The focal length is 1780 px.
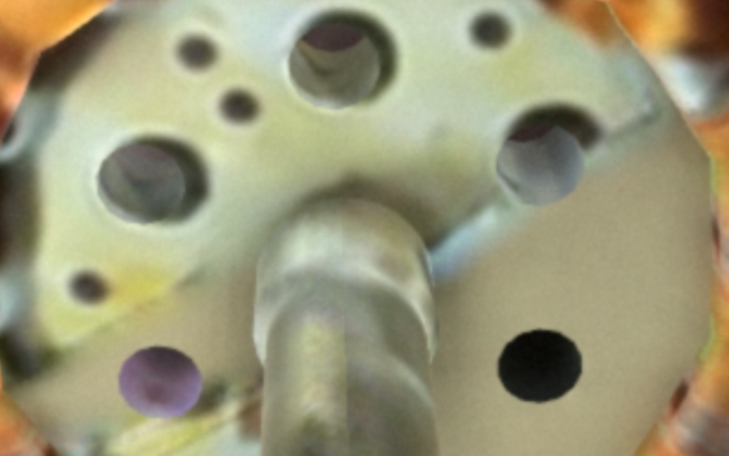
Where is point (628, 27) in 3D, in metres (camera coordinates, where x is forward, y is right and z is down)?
(0.159, 0.023, -0.018)

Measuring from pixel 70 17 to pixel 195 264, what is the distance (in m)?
0.029

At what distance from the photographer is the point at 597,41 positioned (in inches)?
6.37

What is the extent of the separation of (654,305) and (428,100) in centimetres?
3.1

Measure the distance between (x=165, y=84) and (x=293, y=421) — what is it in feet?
0.129

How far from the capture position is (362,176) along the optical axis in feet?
0.548

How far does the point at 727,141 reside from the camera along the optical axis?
16.3 cm

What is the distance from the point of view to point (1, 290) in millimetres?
171

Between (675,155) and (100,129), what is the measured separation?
53 mm

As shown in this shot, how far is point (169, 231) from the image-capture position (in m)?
0.169

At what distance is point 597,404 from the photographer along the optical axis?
0.586 feet

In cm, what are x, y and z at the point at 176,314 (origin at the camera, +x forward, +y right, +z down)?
(17.3, -1.8, 0.8)

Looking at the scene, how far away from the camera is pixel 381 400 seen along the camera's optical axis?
0.138 metres

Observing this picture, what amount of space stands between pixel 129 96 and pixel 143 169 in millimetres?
18

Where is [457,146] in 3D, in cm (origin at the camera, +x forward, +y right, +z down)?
(16.6, 0.9, -0.8)

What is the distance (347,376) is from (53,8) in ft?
0.140

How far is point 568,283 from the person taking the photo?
17.2 centimetres

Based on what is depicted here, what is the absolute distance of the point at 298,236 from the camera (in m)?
0.163
